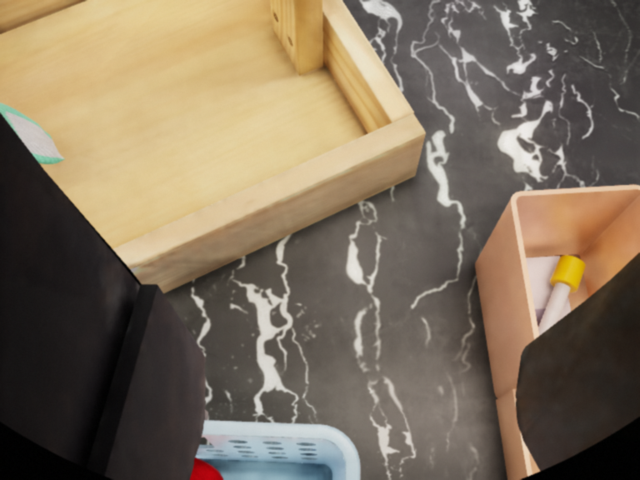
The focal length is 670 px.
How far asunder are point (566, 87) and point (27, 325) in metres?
0.444

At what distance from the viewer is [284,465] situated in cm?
35.4

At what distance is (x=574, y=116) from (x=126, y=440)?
1.383 feet

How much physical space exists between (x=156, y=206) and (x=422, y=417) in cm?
19.8

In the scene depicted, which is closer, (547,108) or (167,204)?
(167,204)

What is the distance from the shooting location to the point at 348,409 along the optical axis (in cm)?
36.6

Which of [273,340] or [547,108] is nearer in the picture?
[273,340]

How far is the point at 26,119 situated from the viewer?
344 millimetres

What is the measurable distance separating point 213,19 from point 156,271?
0.634ft

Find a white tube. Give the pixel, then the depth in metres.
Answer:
(569, 282), 0.355 metres

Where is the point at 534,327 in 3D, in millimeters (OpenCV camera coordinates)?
(93, 38, 290)

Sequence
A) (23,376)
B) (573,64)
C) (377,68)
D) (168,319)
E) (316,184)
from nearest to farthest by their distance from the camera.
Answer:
(23,376) → (168,319) → (316,184) → (377,68) → (573,64)

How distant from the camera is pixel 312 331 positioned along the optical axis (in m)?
0.382

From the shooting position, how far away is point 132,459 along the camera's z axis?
67mm

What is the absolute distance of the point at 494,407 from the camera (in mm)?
365

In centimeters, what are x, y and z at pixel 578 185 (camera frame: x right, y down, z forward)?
(15.9, -3.4, 41.3)

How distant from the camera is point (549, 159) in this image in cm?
42.0

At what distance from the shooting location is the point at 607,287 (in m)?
0.077
